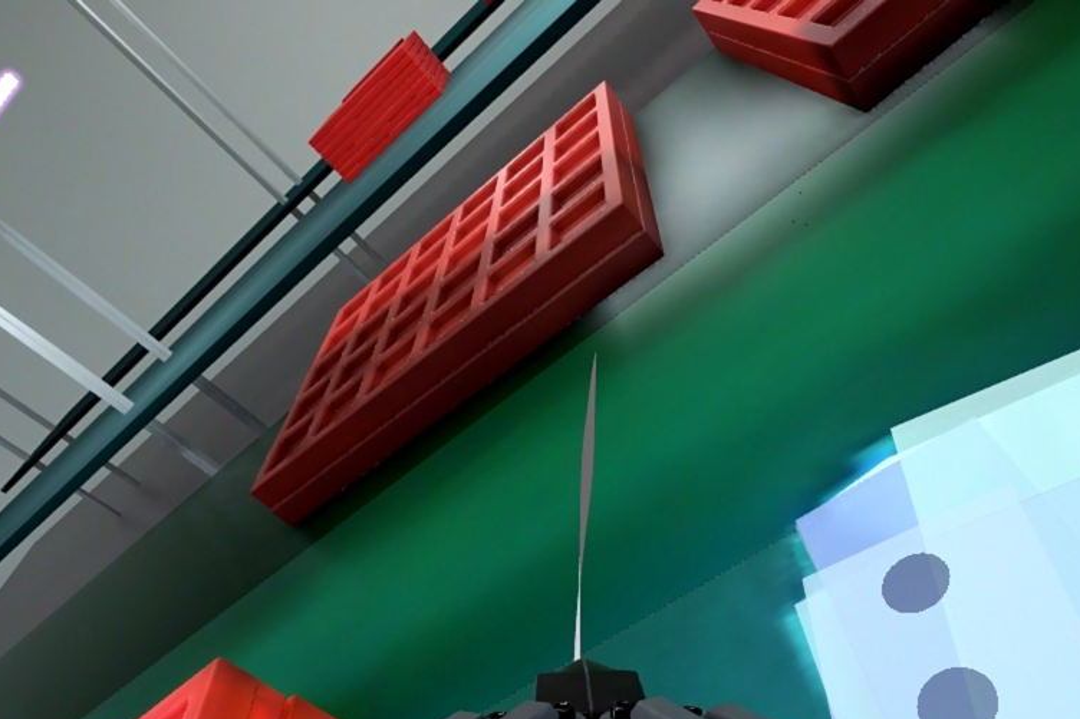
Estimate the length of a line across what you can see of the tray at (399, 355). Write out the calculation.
Actual size ≈ 47.9 cm
Edge pixels: (261, 467), (627, 150)
Apparent size = √((627 − 261)² + (467 − 150)²) = 484 px
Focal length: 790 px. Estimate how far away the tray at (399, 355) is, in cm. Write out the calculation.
Distance = focal length × actual size ÷ apparent size = 790 × 47.9 ÷ 484 = 78.2 cm
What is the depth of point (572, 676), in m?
0.190
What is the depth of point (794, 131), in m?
0.616
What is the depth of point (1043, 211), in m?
0.374
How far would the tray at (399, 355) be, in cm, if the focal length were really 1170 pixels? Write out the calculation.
Distance = focal length × actual size ÷ apparent size = 1170 × 47.9 ÷ 484 = 115.8 cm
